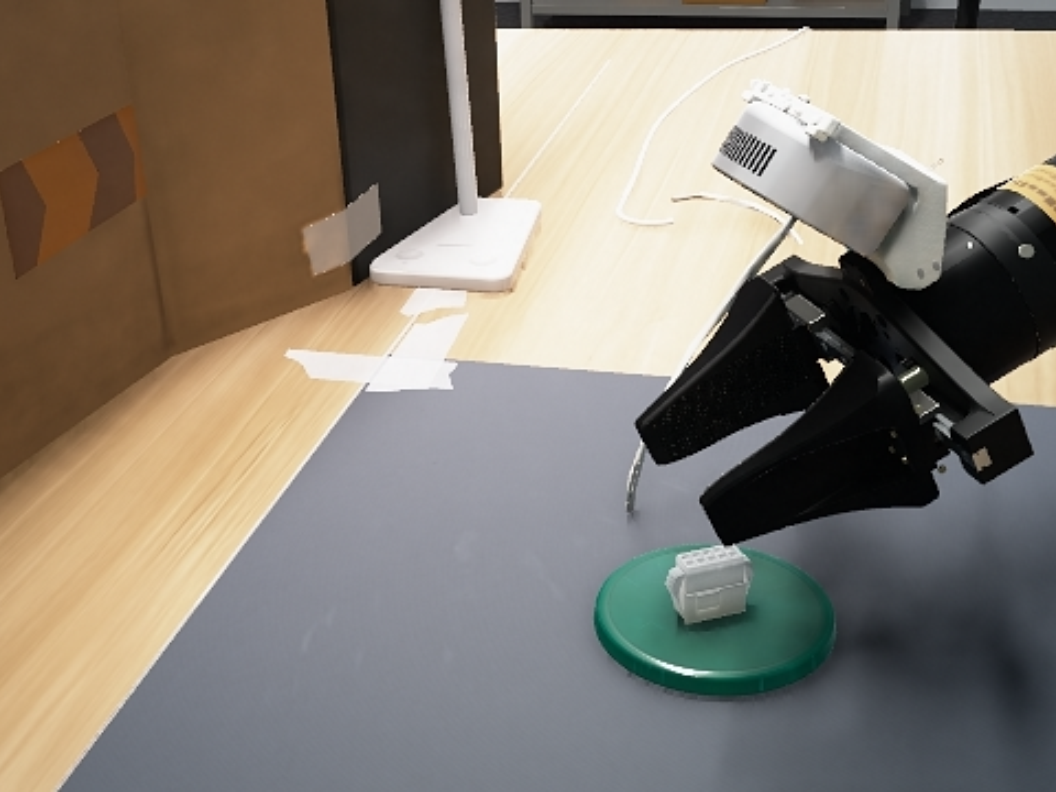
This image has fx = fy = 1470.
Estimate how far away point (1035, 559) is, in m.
0.570
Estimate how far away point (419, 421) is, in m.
0.712
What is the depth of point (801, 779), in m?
0.473
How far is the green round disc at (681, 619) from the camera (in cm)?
53.1
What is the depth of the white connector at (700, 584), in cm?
57.1
